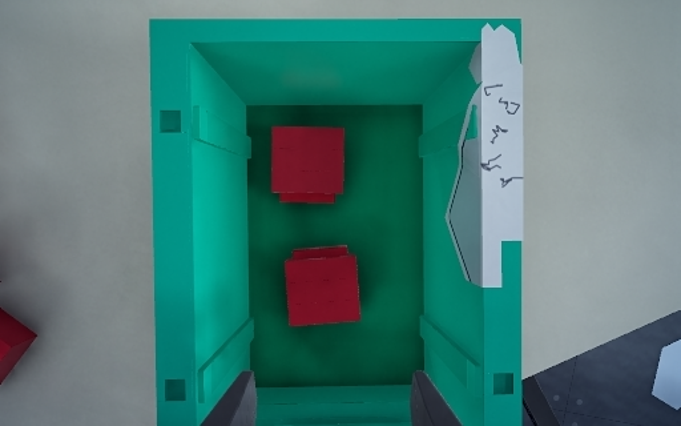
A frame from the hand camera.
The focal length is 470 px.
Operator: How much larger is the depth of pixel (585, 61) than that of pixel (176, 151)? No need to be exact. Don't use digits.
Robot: eight centimetres
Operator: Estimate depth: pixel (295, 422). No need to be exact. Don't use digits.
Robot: twenty centimetres
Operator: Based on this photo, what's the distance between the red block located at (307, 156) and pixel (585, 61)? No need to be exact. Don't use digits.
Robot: fourteen centimetres
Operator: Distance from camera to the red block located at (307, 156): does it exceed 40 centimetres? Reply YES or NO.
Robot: NO
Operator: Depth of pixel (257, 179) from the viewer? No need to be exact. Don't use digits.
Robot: twenty-two centimetres
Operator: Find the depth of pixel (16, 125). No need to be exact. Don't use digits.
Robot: twenty-two centimetres
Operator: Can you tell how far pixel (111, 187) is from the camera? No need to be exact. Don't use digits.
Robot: twenty-two centimetres
